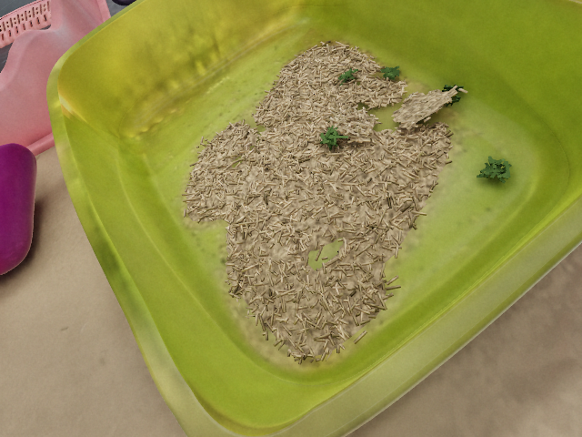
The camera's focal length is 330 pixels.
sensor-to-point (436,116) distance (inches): 9.9
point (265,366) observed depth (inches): 7.2
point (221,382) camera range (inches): 5.4
